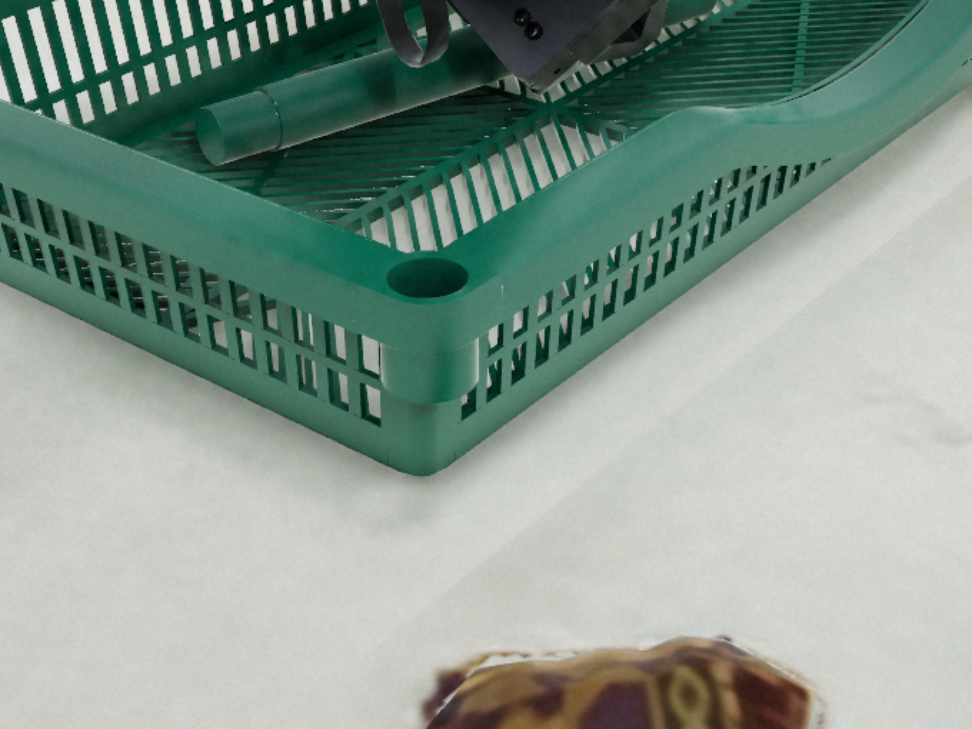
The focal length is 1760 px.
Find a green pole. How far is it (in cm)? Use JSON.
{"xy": [285, 119], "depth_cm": 54.1}
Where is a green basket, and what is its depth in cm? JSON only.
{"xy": [729, 95], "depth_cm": 59.2}
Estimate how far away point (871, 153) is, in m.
0.547
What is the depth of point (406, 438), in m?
0.397
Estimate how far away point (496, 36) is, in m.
0.530
